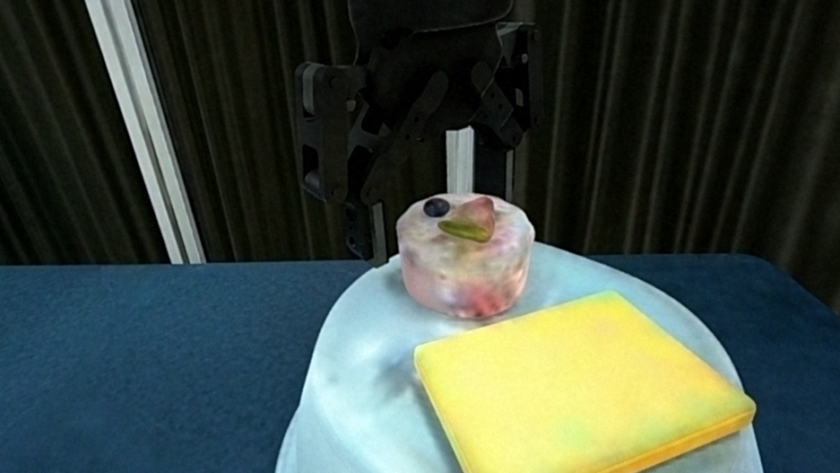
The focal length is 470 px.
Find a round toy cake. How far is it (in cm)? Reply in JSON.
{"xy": [472, 240], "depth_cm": 22.3}
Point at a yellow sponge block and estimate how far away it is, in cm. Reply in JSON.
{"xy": [577, 382], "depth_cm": 17.8}
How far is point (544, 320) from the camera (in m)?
0.208
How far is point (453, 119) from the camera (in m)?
0.235
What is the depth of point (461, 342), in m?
0.201
